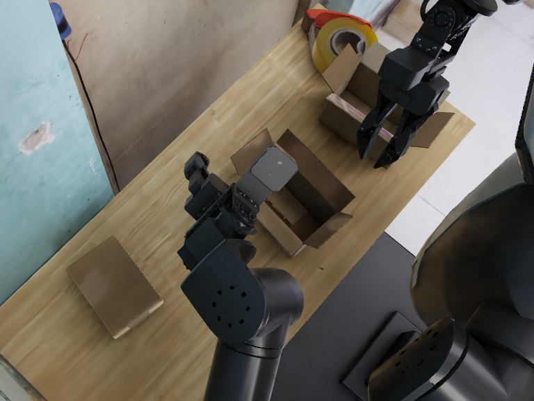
<question>How wide should I open the fingers to get around the brown cardboard box located at 121,284? Tell me briefly.</question>
<answer>The brown cardboard box located at 121,284: about 105 millimeters.</answer>
<question>How long is the brown cardboard box located at 121,284 in reality? Tell me briefly.</question>
<answer>157 millimeters.</answer>
<question>depth of the brown cardboard box located at 121,284
Tell me briefly.</question>
<answer>It's 1000 millimeters away.</answer>
